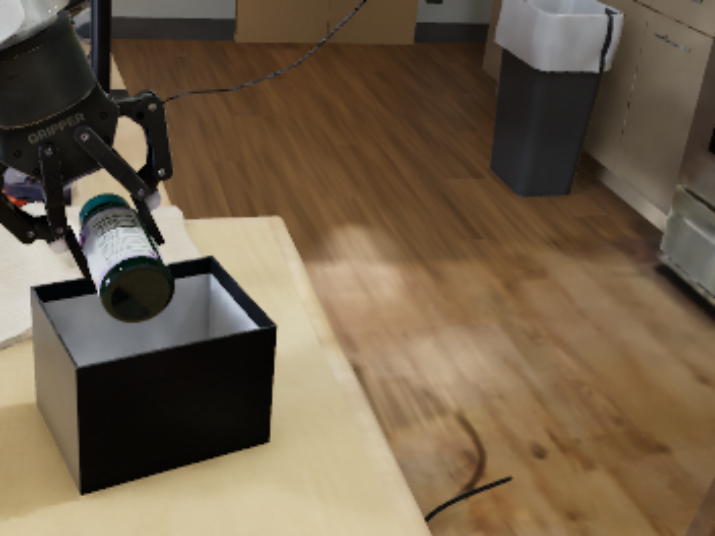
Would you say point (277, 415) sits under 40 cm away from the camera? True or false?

False.

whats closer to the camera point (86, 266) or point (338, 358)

Point (86, 266).

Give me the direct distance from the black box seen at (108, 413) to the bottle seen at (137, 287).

9.5 cm.

